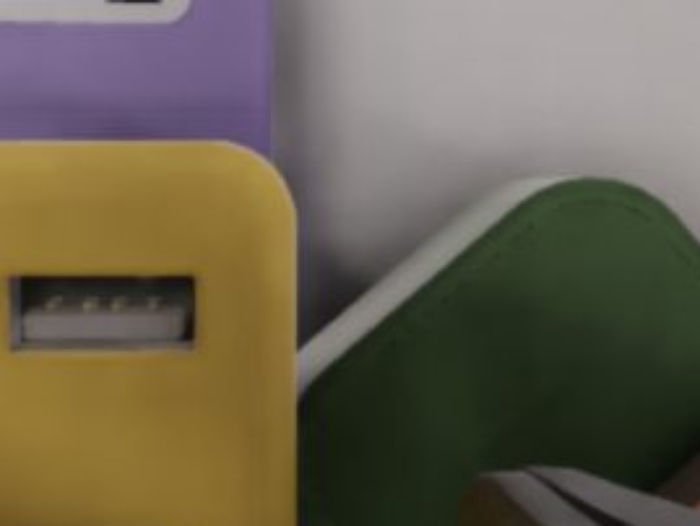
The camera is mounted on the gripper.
Camera-to-yellow plug near [149, 475] range in cm?
=> 12.0 centimetres
Give me the depth of the spot at [107, 519]. I need it in cm.
=> 11.9 centimetres
Depth comparison between the spot at [173, 173] and the spot at [386, 274]: which is farther?
=> the spot at [386, 274]
